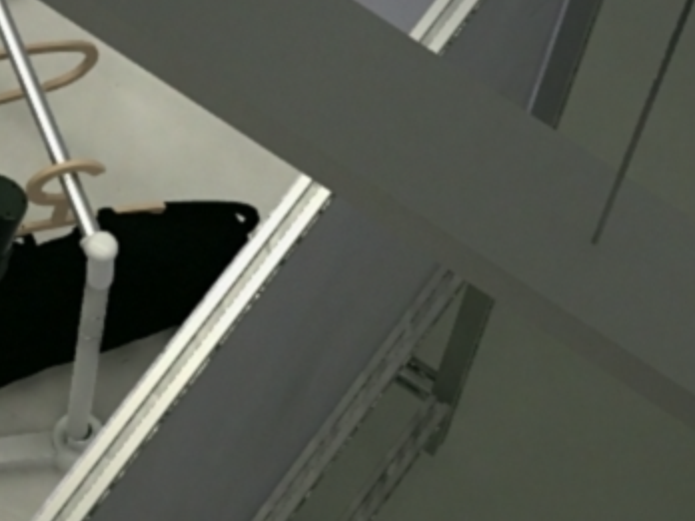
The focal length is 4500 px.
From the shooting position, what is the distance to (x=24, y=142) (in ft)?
15.563

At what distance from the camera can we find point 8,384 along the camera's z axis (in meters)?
4.619

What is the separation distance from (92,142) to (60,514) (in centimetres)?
121.2

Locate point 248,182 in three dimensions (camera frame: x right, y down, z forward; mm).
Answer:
(-105, -82, 4756)

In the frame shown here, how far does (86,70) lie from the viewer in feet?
15.169

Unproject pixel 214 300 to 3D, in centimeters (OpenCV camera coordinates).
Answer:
(-10.9, 3.3, 367.8)

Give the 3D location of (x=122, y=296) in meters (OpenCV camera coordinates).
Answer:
(-0.227, 0.036, 4.540)

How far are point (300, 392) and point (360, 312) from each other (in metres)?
0.108

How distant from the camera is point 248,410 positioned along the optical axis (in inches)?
166.27

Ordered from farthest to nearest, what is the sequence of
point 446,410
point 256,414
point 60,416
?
point 446,410, point 60,416, point 256,414

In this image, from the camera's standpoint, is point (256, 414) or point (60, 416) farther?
point (60, 416)

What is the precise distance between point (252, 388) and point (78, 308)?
41.5cm

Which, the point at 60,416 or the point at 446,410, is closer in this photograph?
the point at 60,416

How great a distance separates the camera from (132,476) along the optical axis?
3.876 m

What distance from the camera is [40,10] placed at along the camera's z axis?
15.799ft

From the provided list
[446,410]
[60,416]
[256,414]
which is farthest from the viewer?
[446,410]

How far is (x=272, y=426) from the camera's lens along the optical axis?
14.468ft

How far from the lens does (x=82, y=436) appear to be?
179.14 inches

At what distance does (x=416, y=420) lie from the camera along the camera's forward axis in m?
5.334

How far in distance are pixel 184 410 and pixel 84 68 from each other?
2.575ft

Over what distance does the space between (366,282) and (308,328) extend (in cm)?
16.8

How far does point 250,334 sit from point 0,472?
659 millimetres
